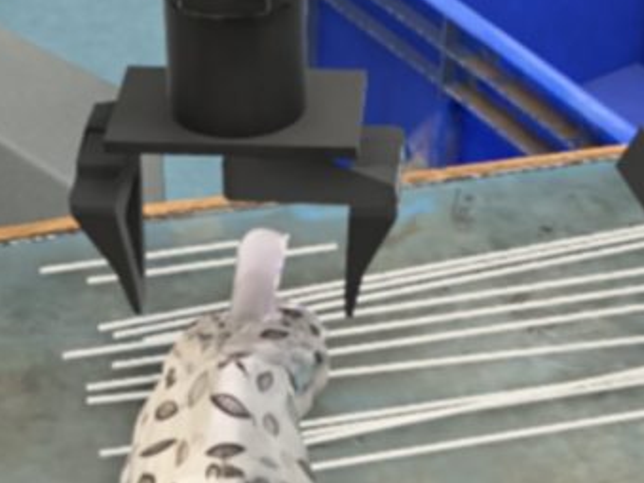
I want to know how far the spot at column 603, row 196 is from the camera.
3.6 ft
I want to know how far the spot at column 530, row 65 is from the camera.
5.0 ft
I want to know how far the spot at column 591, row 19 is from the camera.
6.7 ft
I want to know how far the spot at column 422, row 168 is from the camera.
5.6 ft
